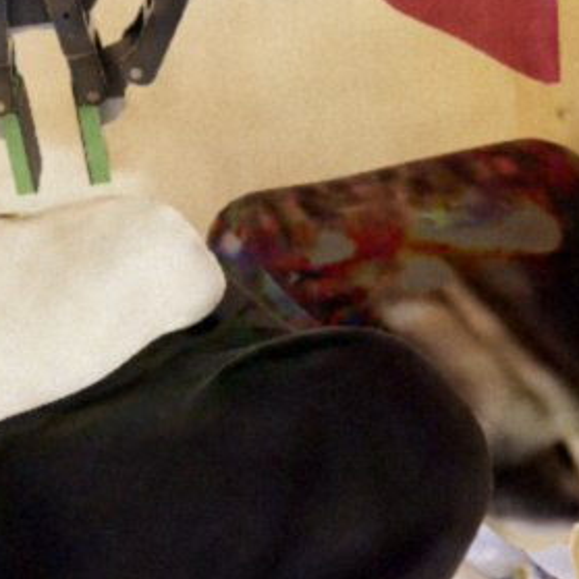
Prompt: Tell me the distance between the camera and the surface at <509, 258>.
A. 0.751 metres
B. 0.411 metres
Response: A.

Prompt: Check whether the distance from the camera to the surface at <189, 304> exceeds 0.95 metres.
A. No
B. Yes
Response: A.

Prompt: Out of the surface at <395, 262> and the surface at <351, 339>, which one is the farther away?
A. the surface at <395, 262>
B. the surface at <351, 339>
Response: A.

Prompt: Guess how far the surface at <353, 179> is from the lens.
A. 0.574 metres
B. 1.137 metres
C. 0.808 metres
D. 0.408 metres
Response: C.

Prompt: Determine whether the surface at <343, 299> is positioned at a distance of less than 1 metre from the camera.
A. Yes
B. No
Response: A.

